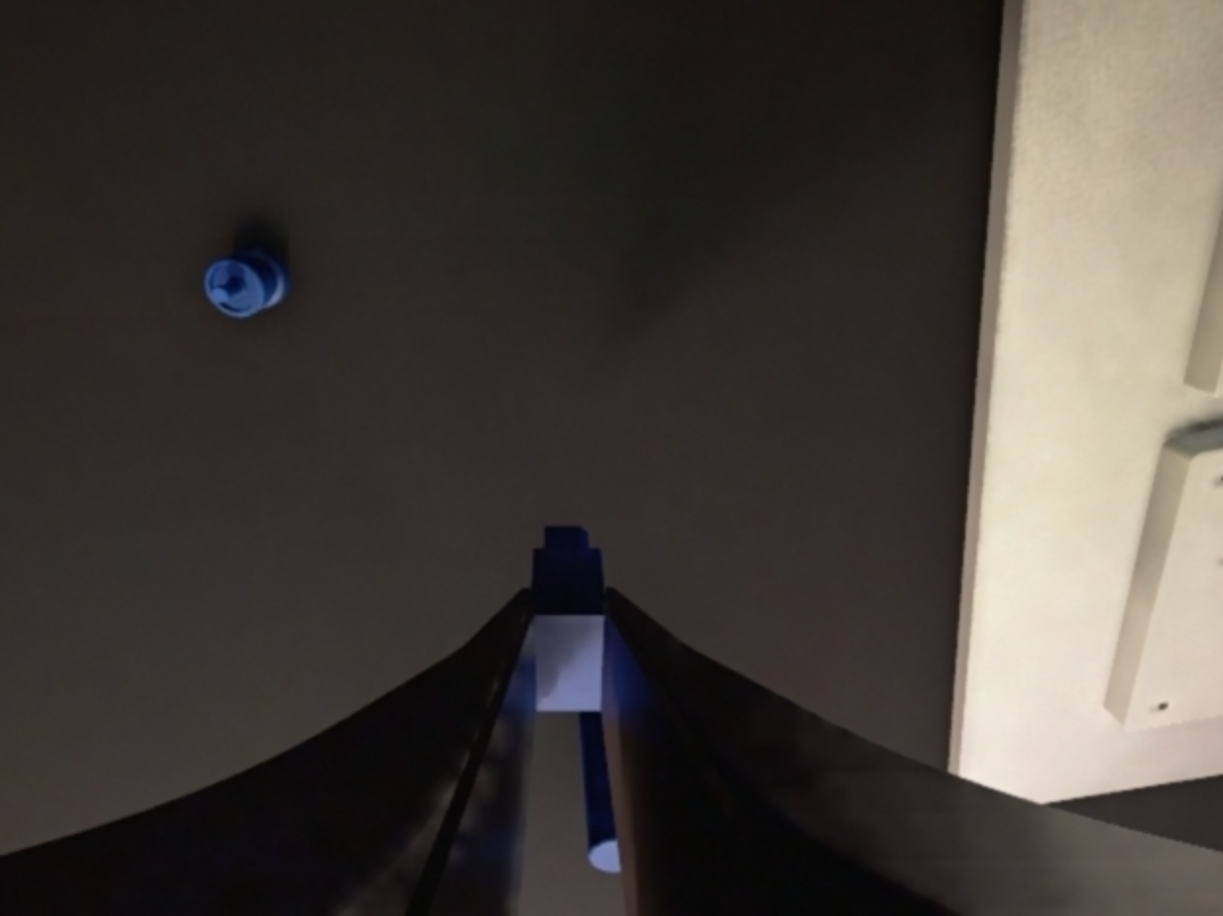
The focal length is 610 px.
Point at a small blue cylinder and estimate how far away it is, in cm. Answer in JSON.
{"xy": [264, 278], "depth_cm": 14.0}
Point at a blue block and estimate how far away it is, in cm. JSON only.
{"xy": [571, 569], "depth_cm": 10.0}
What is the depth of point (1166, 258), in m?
0.150
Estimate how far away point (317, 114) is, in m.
0.137
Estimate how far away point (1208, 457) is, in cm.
16.4
